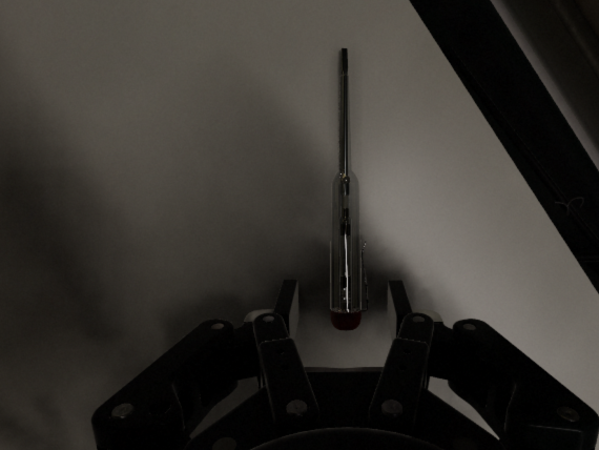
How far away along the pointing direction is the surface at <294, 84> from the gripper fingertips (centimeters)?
approximately 3.5 cm
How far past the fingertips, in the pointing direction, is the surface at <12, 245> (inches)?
approximately 0.6 in
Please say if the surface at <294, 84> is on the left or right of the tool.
left
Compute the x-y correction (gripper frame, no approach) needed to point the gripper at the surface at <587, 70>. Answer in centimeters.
18.6 cm to the right; 11.6 cm up
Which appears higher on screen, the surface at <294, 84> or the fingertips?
the surface at <294, 84>
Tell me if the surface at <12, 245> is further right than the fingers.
no
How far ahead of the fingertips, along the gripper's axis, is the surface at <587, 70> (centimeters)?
approximately 14.3 cm
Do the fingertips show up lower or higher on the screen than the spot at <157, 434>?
higher
